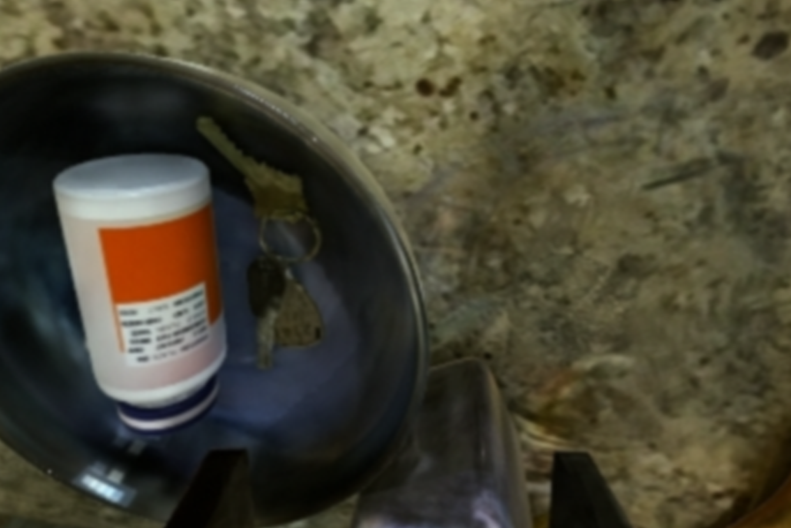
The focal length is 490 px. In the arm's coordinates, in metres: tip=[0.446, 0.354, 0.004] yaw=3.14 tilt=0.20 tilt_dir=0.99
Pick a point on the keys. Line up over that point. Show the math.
Keys: at (284, 303)
Where the gripper would land: (416, 332)
Offset right in the image: about -0.062 m
Offset up in the image: about -0.024 m, ignoring height (the point only appears above the landing spot because of the viewpoint)
Image right, in the arm's axes = (cos(yaw), sin(yaw)) = (cos(3.14), sin(3.14)) = (-1.000, 0.002)
Image up, in the arm's axes = (-sin(yaw), cos(yaw)) = (-0.002, -1.000)
Move = offset right * image right + offset up * image up = -0.062 * (-1.000, 0.002) + (-0.024) * (-0.002, -1.000) = (0.062, 0.024) m
Goal = tip + move = (0.446, 0.354) + (0.062, 0.024) = (0.508, 0.378) m
Distance to move = sqrt(0.062^2 + 0.024^2) = 0.066 m
Lined up already (within 0.02 m)? 0.066 >= 0.02, so no
